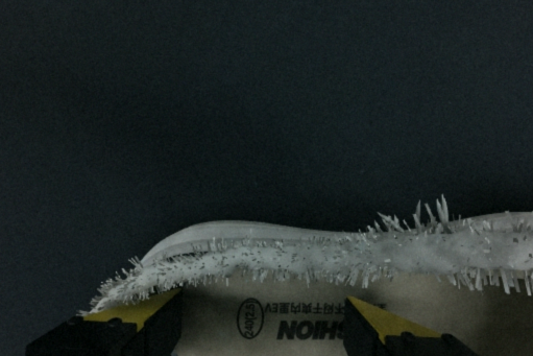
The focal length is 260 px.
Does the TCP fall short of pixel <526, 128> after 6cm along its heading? no
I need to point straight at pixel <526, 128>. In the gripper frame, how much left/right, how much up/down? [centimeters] right: 14.1cm / up: 8.8cm
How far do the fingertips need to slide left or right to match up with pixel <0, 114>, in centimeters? left: 13.4cm
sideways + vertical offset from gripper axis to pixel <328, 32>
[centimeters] right: 3.4cm / up: 13.9cm
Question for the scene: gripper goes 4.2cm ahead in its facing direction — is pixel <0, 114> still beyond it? no
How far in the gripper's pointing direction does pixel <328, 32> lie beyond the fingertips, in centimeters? 2.6cm
